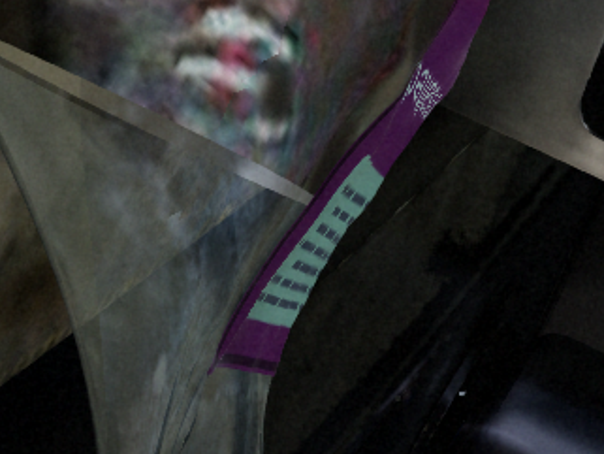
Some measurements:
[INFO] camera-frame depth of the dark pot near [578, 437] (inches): 17.3
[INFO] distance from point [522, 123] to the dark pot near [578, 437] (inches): 7.3
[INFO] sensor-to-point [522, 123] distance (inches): 11.5
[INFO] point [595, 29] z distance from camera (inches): 10.8
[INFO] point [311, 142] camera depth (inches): 5.2
